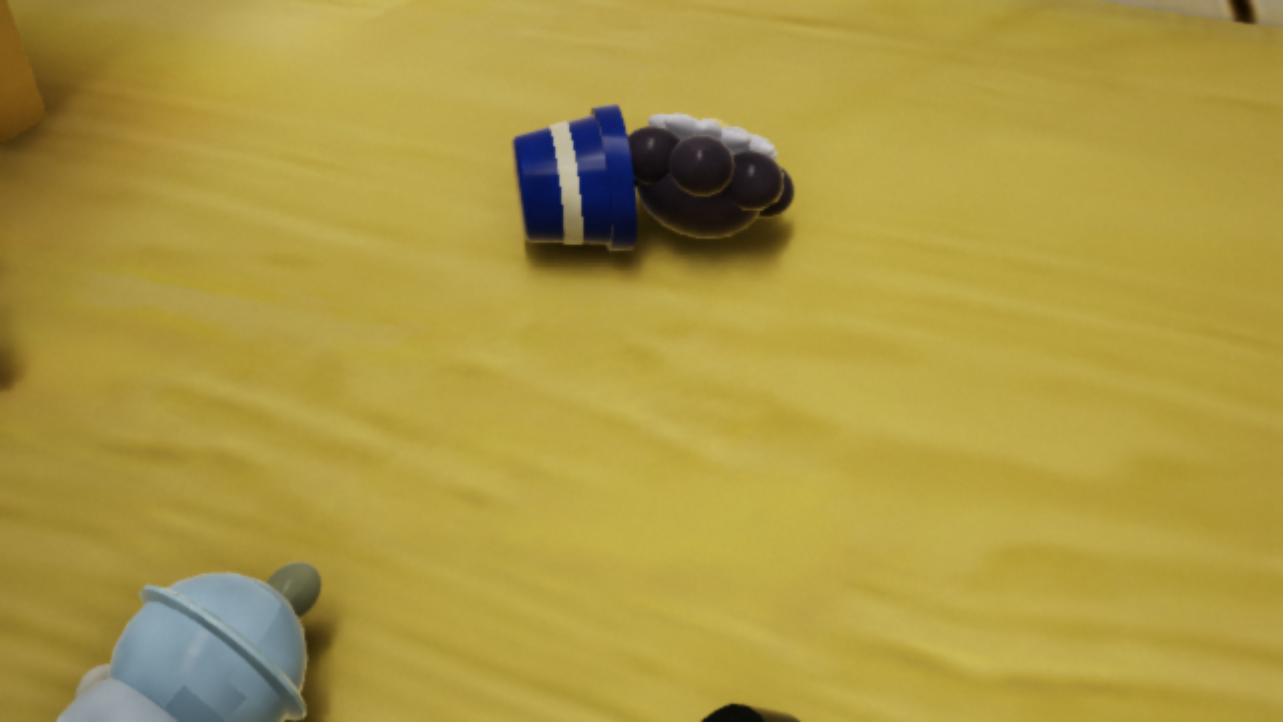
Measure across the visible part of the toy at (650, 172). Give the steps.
Physical size ≈ 4.3 cm
Edges: (515, 190), (777, 156)
Size in pixels = √((777 − 515)² + (190 − 156)²) = 264 px
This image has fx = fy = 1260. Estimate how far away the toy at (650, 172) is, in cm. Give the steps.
Depth = focal length × physical size / size in pixels = 1260 × 4.3 / 264 = 20.5 cm
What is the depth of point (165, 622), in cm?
13.5
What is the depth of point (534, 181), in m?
0.20
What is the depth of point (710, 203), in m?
0.20
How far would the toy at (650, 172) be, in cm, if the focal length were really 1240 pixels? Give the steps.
Depth = focal length × physical size / size in pixels = 1240 × 4.3 / 264 = 20.2 cm
